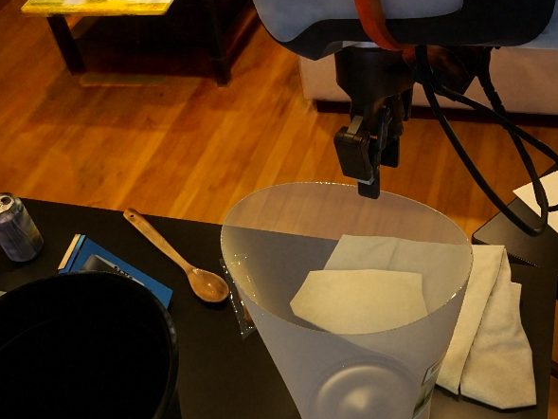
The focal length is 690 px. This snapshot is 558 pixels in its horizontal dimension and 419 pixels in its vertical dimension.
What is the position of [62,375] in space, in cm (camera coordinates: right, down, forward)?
(-26.8, 20.6, 84.7)

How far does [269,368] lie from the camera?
3.190 feet

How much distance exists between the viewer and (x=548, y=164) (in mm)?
2239

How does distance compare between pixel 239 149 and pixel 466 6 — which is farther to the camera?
pixel 239 149

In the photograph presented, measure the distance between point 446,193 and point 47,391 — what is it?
162.0 centimetres

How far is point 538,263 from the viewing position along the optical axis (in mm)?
1392

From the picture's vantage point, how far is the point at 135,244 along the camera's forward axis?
1.19 meters

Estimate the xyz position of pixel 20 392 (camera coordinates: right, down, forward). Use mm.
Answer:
(-309, 219, 816)

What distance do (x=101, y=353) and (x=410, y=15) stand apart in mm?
637

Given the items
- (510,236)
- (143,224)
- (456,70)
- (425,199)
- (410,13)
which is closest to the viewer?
(410,13)

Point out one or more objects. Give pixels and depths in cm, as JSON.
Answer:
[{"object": "wooden spoon", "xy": [206, 287], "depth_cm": 108.9}, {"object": "white translucent container", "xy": [341, 256], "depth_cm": 82.7}]

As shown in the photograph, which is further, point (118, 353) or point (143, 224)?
point (143, 224)

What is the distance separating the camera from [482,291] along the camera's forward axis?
0.98 metres

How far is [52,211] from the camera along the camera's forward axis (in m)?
1.28

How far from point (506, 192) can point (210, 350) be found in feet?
4.74

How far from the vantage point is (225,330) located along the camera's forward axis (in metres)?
1.03

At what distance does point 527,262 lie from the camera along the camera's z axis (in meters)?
1.40

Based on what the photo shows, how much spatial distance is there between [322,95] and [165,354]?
6.232ft
